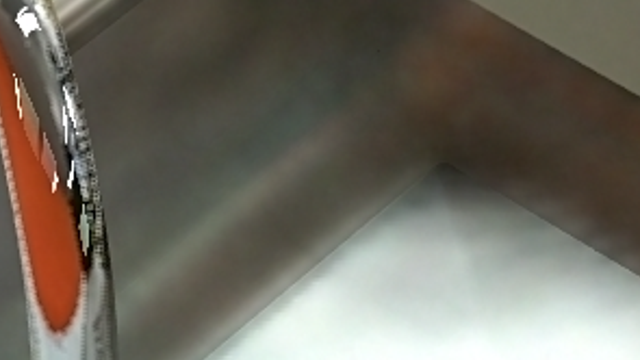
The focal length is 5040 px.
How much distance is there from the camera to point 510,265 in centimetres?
157.4

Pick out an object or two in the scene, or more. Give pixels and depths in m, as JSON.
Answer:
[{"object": "faucet spout", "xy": [57, 196], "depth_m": 1.129}]

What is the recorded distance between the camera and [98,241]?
3.726 ft

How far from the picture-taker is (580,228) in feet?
5.198

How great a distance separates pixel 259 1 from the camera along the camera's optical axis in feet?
5.125

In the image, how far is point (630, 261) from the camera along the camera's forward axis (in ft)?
5.165

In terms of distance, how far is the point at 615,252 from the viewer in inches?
62.08

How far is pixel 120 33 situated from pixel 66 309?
379 millimetres

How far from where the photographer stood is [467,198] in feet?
5.233

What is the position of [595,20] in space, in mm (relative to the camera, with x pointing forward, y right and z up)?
(779, 43, 25)

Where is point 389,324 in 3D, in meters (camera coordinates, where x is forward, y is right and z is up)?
(1.558, 0.021, -0.045)

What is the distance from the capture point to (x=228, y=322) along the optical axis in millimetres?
1558

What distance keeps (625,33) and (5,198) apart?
74.0 cm
